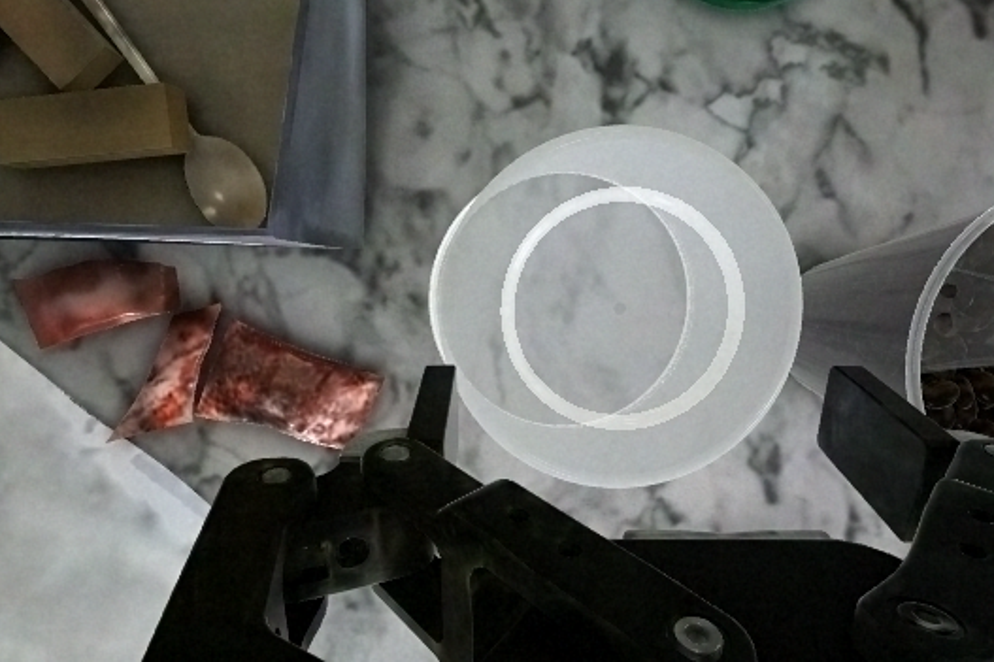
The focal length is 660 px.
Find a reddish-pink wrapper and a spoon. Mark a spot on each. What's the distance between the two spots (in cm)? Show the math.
Reddish-pink wrapper: pixel (55, 310), depth ≈ 28.2 cm
Spoon: pixel (232, 180), depth ≈ 28.3 cm
Gap in the image plane ≈ 9.3 cm
Depth gap = 28.3 - 28.2 = 0.1 cm
Distance = √(gap in the image plane² + depth gap²) = √(9.3² + 0.1²) = 9.3 cm
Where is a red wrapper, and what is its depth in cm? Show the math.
Location: (312, 398)
Edges: (211, 366), (363, 425)
Span in pixels = √((363 - 211)² + (425 - 366)²) = 163 px
True span ≈ 7.0 cm
Depth = focal length · true span / span in pixels = 660 · 7.0 / 163 = 28.3 cm
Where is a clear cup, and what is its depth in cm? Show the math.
Location: (687, 327)
Edges: (490, 436), (749, 177)
Span in pixels = √((749 - 490)² + (436 - 177)²) = 366 px
True span ≈ 8.5 cm
Depth = focal length · true span / span in pixels = 660 · 8.5 / 366 = 15.3 cm
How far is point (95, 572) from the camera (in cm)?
29.4
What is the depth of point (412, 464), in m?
0.107
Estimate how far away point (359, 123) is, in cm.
26.9
